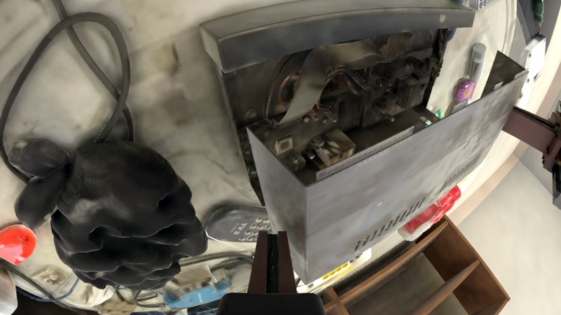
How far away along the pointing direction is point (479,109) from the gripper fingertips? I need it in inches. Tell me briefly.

Around 1.0 inches to go.

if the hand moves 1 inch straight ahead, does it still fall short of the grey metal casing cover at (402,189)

no

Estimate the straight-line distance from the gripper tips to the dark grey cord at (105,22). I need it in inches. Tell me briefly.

About 5.9 inches.

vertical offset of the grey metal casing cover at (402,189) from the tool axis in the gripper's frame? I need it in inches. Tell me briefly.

Moving 1.1 inches up aligns it.

